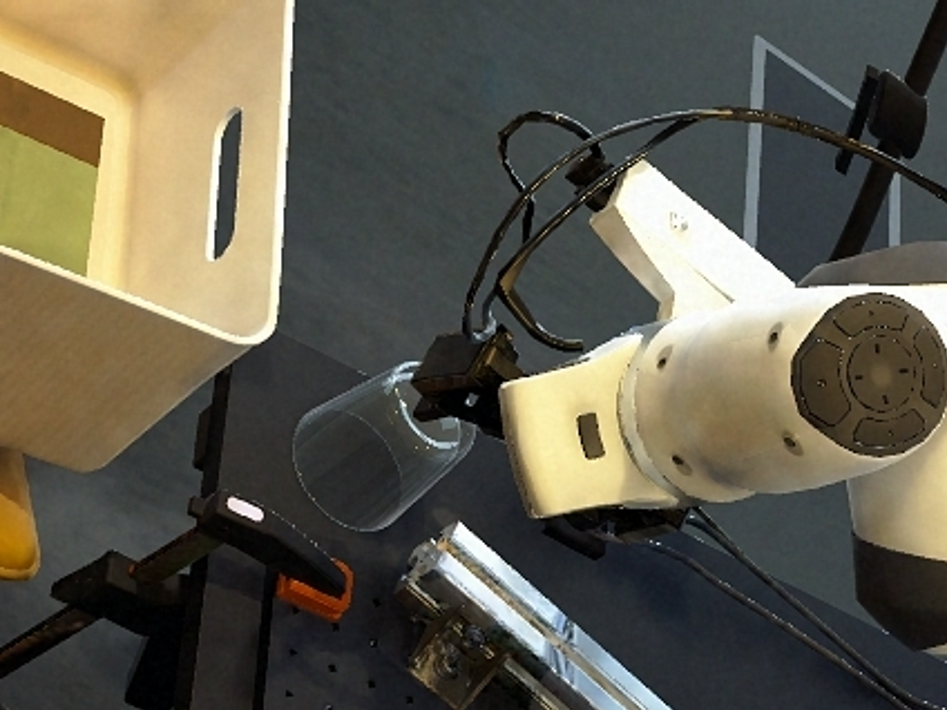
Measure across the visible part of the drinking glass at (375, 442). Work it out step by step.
True span ≈ 7.1 cm
Edges: (335, 397), (421, 494)
Span in pixels = √((421 - 335)² + (494 - 397)²) = 130 px
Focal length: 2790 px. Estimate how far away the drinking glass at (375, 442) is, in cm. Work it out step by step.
Depth = focal length · true span / span in pixels = 2790 · 7.1 / 130 = 152.4 cm
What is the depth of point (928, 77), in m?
1.470
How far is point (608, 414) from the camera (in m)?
1.256
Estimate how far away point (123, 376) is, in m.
1.379
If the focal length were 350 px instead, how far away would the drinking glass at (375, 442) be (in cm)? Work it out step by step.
Depth = focal length · true span / span in pixels = 350 · 7.1 / 130 = 19.1 cm
